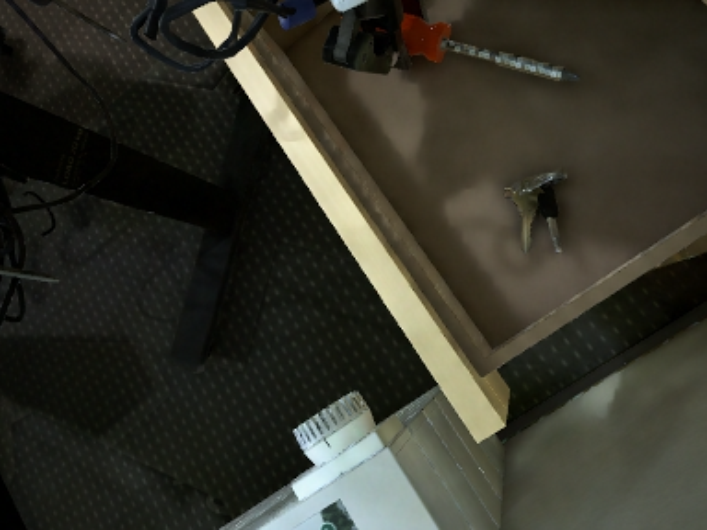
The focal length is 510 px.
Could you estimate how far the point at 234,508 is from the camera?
40.28 inches

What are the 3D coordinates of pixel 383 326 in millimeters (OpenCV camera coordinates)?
(58, 116, 966)

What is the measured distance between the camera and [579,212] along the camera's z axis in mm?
374

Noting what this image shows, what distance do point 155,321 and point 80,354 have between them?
21.4cm

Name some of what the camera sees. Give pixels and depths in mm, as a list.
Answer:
- orange screwdriver (422, 43): 389 mm
- keys (540, 195): 369 mm

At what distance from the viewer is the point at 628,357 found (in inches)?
30.49

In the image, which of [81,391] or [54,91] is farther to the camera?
[54,91]

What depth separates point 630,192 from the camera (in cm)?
36.4

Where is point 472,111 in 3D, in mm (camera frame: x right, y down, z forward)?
(94, -122, 406)

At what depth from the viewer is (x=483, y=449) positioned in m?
0.609

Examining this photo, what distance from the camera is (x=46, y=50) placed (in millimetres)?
1301

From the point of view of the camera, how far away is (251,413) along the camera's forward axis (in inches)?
40.64

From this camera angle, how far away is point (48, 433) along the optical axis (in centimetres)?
118.1

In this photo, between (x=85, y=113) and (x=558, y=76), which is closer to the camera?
(x=558, y=76)

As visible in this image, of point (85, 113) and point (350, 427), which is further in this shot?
point (85, 113)

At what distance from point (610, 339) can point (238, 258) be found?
71.7 centimetres

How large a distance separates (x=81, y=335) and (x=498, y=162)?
43.20 inches

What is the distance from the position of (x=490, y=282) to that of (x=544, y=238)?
51mm
